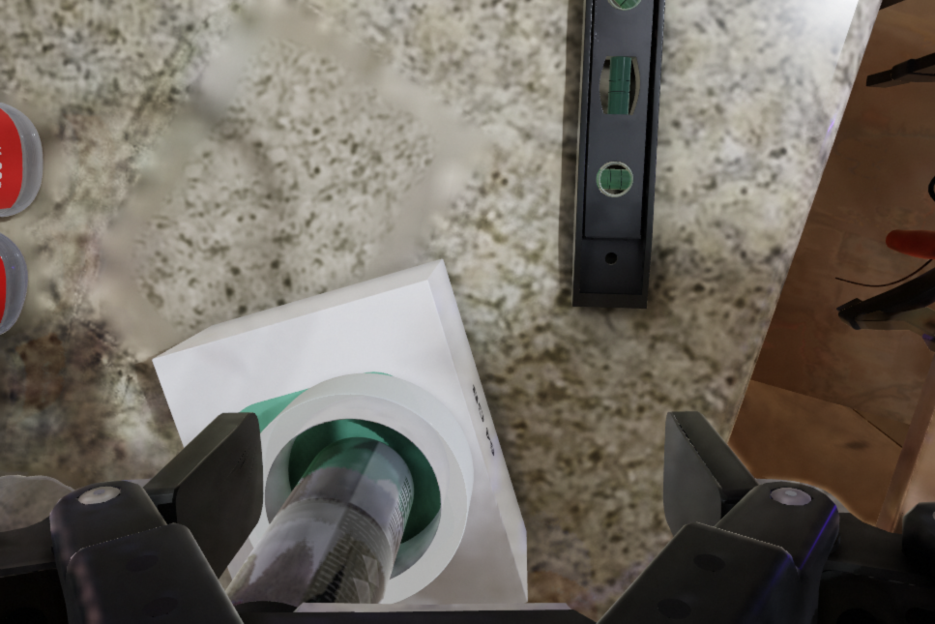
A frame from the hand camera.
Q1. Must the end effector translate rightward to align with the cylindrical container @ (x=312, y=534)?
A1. No

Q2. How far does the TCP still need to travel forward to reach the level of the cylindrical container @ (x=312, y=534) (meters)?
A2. 0.091 meters or so.

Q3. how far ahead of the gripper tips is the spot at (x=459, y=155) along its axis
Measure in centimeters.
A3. Estimated 24.3 centimeters.

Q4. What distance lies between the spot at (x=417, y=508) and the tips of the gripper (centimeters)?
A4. approx 21.0 centimeters

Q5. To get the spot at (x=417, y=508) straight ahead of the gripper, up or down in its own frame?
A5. It's down.

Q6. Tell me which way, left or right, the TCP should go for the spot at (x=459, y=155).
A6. The answer is left.

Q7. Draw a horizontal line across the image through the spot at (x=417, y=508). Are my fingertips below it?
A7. No.

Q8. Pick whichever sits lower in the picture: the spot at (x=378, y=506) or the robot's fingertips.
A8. In the picture, the spot at (x=378, y=506) appears lower than the robot's fingertips.

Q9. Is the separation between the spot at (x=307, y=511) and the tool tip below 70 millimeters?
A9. No

